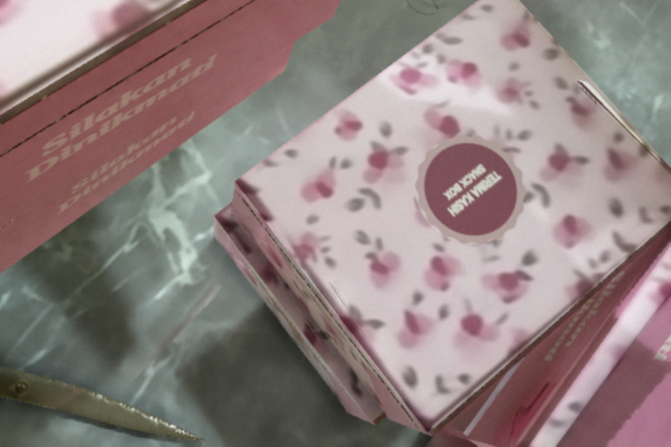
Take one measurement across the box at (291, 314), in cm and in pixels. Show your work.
True span ≈ 11.7 cm
Edges: (217, 212), (371, 423)
Span in the image = √((371 − 217)² + (423 − 212)²) = 261 px
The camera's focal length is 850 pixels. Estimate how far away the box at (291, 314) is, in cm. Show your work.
Depth = focal length × true span ÷ span in the image = 850 × 11.7 ÷ 261 = 38.1 cm
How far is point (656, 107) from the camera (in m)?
0.491
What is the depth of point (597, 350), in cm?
31.2
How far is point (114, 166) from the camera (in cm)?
27.2
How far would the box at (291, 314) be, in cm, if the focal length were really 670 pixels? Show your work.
Depth = focal length × true span ÷ span in the image = 670 × 11.7 ÷ 261 = 30.0 cm
